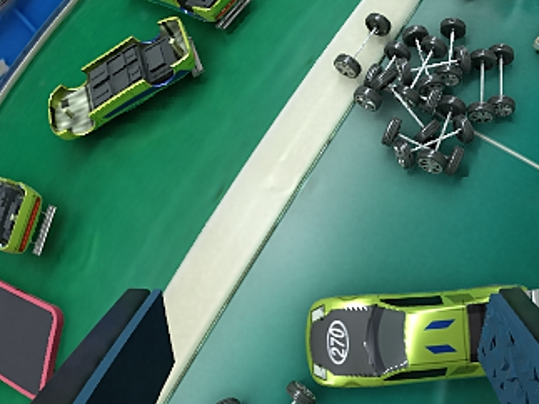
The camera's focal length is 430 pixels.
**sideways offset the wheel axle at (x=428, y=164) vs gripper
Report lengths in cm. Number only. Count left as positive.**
-6.8

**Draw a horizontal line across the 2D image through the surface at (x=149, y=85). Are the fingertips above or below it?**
below

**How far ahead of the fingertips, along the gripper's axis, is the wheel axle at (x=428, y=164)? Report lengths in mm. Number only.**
185

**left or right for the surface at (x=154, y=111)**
left

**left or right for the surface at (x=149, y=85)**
left

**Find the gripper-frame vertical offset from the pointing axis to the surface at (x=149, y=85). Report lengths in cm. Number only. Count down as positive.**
-5.4

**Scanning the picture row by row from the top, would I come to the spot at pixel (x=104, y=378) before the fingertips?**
no

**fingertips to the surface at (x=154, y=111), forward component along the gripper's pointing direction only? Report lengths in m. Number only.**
0.264

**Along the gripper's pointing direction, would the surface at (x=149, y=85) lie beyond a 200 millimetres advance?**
yes

